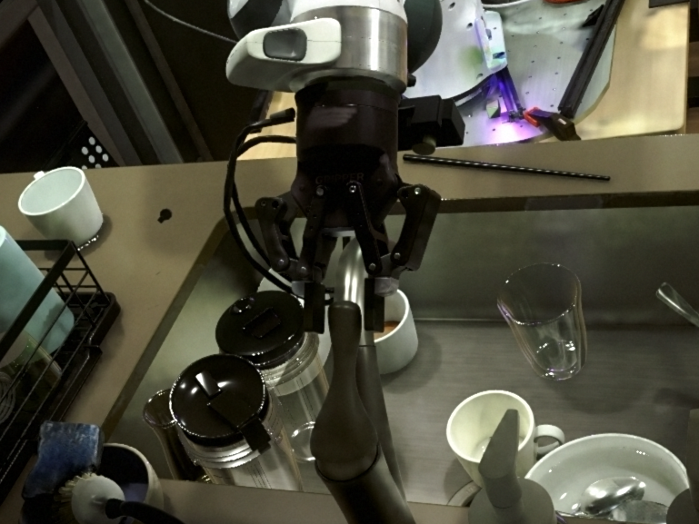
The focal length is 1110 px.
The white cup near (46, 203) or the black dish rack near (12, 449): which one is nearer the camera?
the black dish rack
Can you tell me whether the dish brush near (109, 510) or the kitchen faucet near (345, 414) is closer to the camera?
the kitchen faucet
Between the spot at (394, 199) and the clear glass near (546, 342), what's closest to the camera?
the spot at (394, 199)
